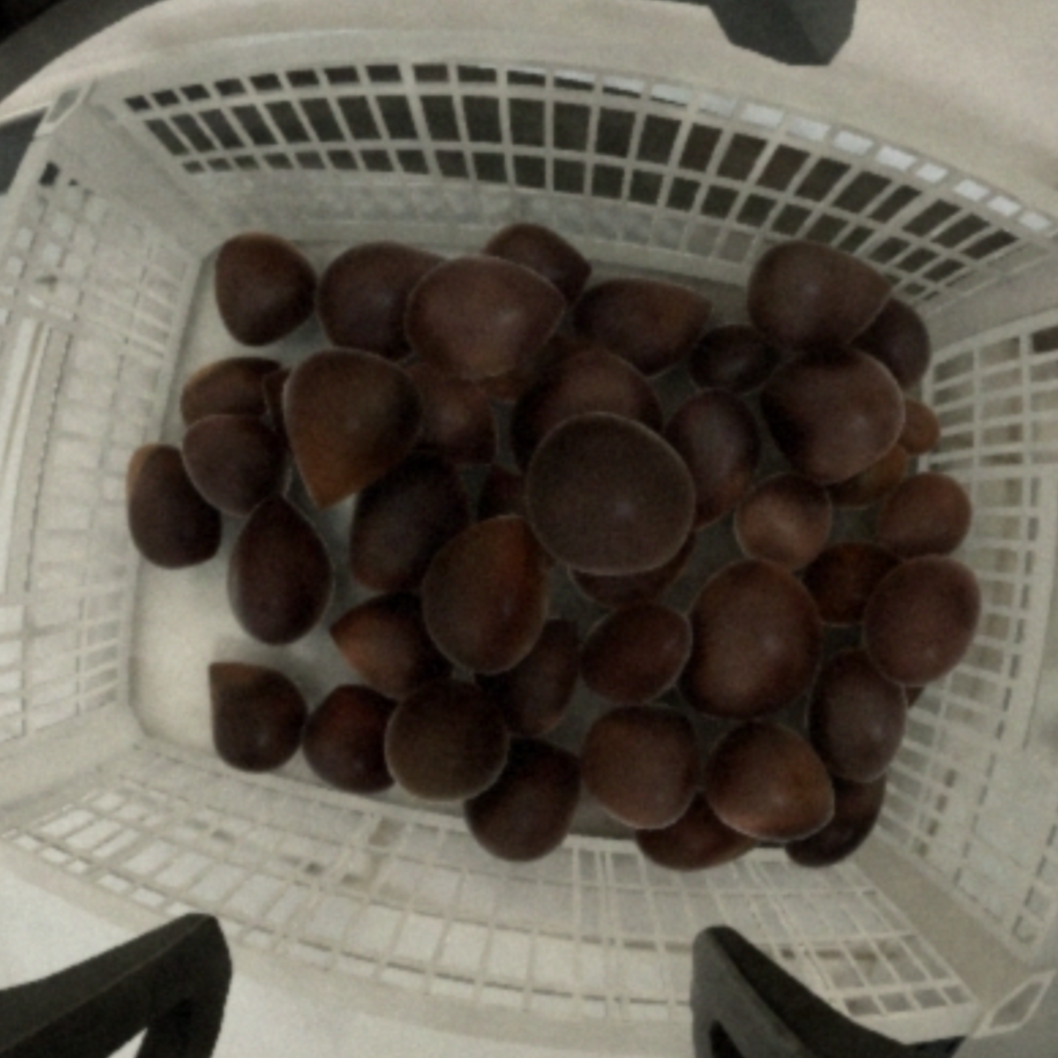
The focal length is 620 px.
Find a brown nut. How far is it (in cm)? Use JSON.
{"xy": [353, 399], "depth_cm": 19.3}
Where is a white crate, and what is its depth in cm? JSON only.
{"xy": [991, 985], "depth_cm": 13.5}
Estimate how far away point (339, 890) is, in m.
0.198
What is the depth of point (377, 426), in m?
0.198
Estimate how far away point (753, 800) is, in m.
0.207
